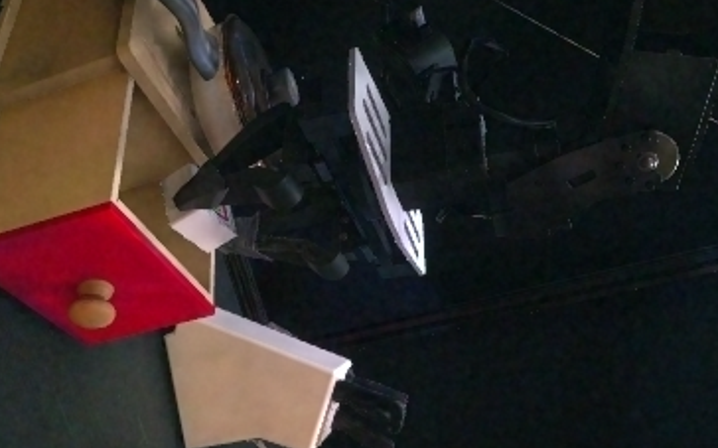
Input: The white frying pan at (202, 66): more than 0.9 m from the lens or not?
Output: no
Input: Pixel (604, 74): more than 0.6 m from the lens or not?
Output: no
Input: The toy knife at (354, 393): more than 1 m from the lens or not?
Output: no
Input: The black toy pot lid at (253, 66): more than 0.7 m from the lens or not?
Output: no
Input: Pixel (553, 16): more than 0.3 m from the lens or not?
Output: yes
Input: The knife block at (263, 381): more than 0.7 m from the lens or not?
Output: no
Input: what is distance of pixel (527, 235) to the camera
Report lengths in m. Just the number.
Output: 0.315
